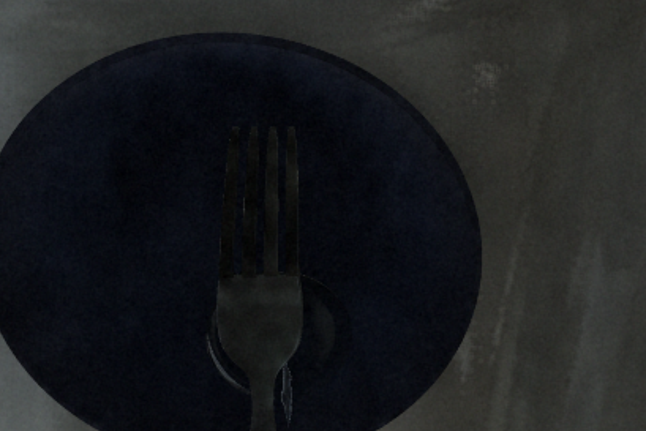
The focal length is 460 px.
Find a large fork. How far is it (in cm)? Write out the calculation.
Position in the image: (258, 305)
Endpoints: (224, 351), (294, 351)
Apparent size = 294 - 224 = 70 px
Real size ≈ 2.1 cm
Distance from the camera = focal length × real size / apparent size = 460 × 2.1 / 70 = 13.8 cm
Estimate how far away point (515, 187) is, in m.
0.216
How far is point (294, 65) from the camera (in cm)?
16.1
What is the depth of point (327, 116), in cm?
19.1
